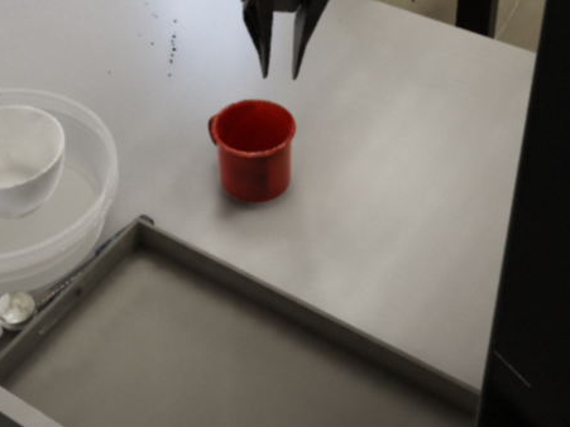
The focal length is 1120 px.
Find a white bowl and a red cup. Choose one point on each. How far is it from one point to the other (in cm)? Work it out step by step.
White bowl: at (12, 176), depth ~ 124.8 cm
Red cup: at (244, 154), depth ~ 117.2 cm
Offset across the image ~ 25.6 cm
Depth offset = 124.8 - 117.2 = 7.6 cm
Distance = sqrt(offset across the image**2 + depth offset**2) = sqrt(25.6**2 + 7.6**2) = 26.7 cm
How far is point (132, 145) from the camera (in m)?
1.316
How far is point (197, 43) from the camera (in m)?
1.460
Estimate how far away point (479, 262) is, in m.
1.139
